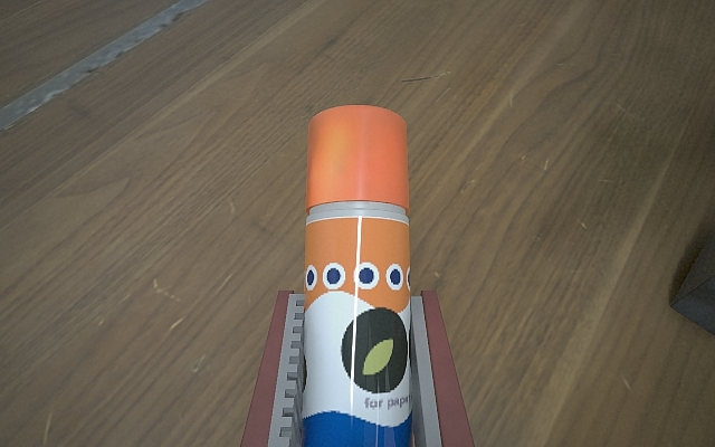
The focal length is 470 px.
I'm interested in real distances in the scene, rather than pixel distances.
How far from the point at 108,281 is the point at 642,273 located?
0.280 m

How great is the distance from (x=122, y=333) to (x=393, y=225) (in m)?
0.172

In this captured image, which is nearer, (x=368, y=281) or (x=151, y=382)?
(x=368, y=281)

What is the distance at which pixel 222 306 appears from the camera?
0.765ft

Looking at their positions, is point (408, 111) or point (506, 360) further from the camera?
point (408, 111)

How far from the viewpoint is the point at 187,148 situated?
29.1 centimetres

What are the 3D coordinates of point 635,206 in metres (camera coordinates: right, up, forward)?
(0.164, 0.010, 0.277)

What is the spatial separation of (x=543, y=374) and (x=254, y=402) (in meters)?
0.168

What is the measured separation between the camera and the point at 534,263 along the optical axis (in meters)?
0.253

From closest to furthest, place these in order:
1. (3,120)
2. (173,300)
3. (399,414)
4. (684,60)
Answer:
(399,414), (173,300), (3,120), (684,60)

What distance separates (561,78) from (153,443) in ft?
1.108

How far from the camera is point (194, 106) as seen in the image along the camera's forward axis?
1.024 ft

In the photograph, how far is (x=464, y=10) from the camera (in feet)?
1.265

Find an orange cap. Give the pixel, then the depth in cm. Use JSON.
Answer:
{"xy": [346, 155], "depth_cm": 11.3}

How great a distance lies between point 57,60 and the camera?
0.333 m

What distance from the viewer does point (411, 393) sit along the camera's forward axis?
11.2cm

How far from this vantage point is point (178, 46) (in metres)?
0.347

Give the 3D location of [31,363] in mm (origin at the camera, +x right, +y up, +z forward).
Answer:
(-149, -64, 215)
